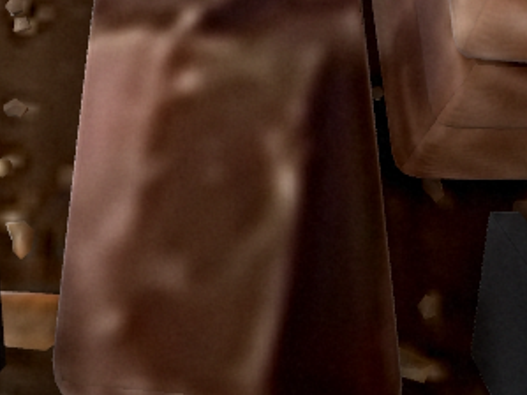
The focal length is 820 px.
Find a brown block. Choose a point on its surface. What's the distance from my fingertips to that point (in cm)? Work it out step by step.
Where the fingertips would meet: at (240, 283), depth ≈ 9.2 cm
Brown block: at (228, 149), depth ≈ 9.2 cm
Ahead = object depth - fingertip depth = 9.2 - 9.2 = 0.0 cm
Right of the fingertips ≈ -0.1 cm
Down from the fingertips ≈ -1.5 cm
Distance = √(ahead² + right² + down²) = √(0.0² + (-0.1)² + (-1.5)²) = 1.5 cm
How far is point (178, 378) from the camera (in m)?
0.08
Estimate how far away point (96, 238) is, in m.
0.09
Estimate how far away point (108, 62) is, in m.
0.10
